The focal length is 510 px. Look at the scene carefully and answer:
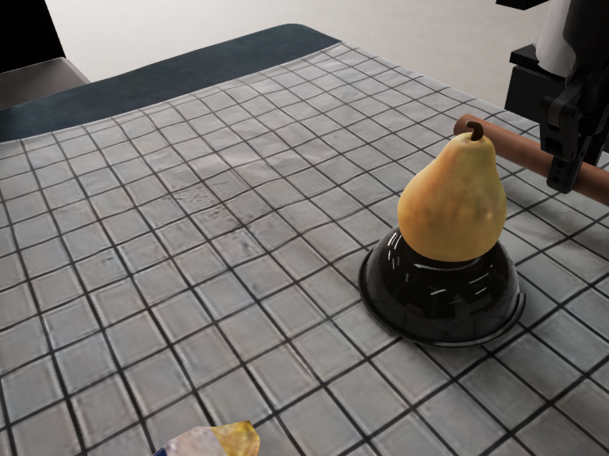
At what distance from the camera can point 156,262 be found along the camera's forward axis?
1.504ft

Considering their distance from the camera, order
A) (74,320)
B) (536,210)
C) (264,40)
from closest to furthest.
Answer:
1. (74,320)
2. (536,210)
3. (264,40)

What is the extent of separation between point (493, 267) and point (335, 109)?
357 millimetres

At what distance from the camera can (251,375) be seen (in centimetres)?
36.0

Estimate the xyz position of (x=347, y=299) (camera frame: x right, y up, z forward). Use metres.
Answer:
(0.035, -0.058, 0.411)

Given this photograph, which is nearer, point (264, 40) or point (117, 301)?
point (117, 301)

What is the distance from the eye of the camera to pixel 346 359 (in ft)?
1.20

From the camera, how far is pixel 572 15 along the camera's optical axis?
36.5 cm

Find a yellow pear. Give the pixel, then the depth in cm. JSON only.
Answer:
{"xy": [462, 180], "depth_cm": 32.5}

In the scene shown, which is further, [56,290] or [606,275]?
[56,290]

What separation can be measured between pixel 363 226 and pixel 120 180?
0.28 m

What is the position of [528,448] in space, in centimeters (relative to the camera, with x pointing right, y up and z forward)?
(13.7, -13.5, 30.9)

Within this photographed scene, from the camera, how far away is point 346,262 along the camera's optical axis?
0.44m

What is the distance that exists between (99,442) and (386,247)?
0.24m

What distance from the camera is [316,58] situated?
799 mm

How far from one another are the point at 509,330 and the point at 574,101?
0.578 feet

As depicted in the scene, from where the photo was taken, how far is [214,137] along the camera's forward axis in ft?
2.05

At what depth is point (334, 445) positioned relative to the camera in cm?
31.8
